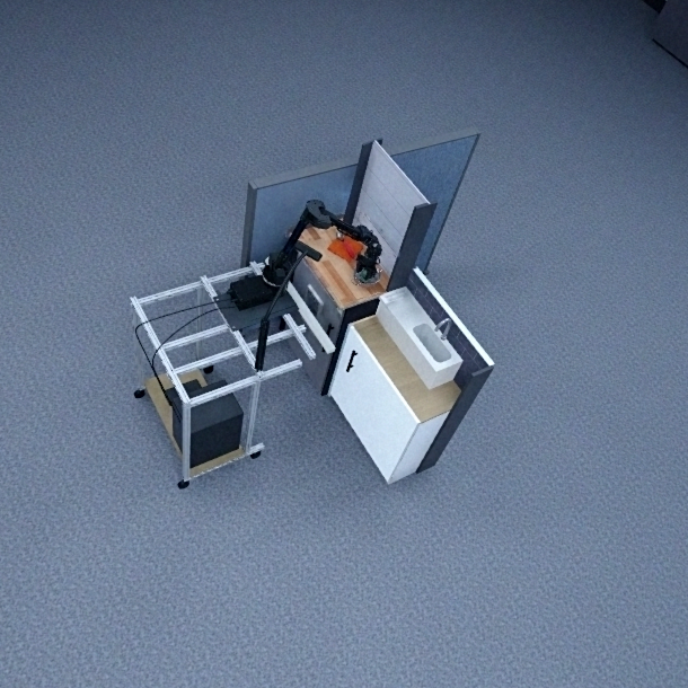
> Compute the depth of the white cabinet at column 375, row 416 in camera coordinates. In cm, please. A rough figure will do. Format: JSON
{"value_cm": 269}
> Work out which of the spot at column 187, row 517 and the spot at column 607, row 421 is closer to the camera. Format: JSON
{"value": "spot at column 187, row 517"}
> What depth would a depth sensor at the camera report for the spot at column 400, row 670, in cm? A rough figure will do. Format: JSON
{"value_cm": 238}
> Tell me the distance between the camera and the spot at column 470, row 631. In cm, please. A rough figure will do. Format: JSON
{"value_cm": 251}
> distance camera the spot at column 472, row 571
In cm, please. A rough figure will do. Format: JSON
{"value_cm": 265}
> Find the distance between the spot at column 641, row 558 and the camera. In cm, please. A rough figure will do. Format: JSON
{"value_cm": 281}
